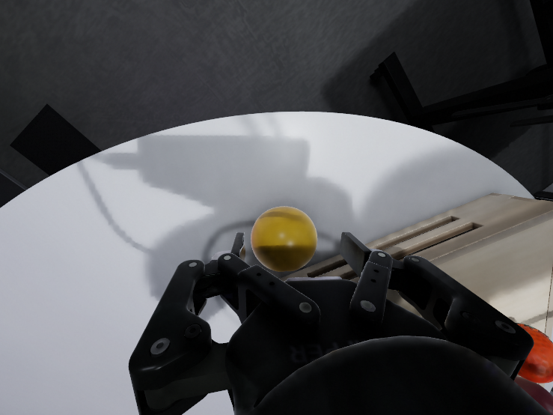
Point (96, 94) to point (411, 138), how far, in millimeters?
Approximately 1110 mm.

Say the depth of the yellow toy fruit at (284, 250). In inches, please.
5.6 in or so.

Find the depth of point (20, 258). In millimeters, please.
Estimated at 168 mm.

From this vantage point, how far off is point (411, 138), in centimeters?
I'd say 18.5 cm.

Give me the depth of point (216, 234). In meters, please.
It's roughly 0.186 m from the lens.

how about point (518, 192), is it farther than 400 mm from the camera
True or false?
False

